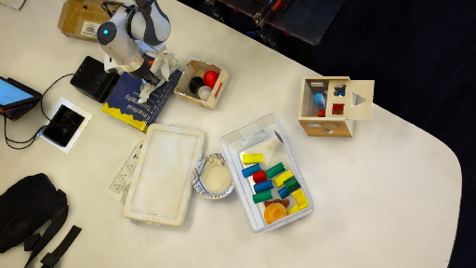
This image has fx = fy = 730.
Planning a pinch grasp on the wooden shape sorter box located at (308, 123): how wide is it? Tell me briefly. I'd put it at 0.21 meters.
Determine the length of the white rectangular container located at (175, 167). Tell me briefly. Approximately 0.34 meters.
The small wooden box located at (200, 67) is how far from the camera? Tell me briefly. 2.48 meters, roughly.
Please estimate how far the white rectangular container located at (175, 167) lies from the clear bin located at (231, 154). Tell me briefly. Estimated: 0.20 meters.
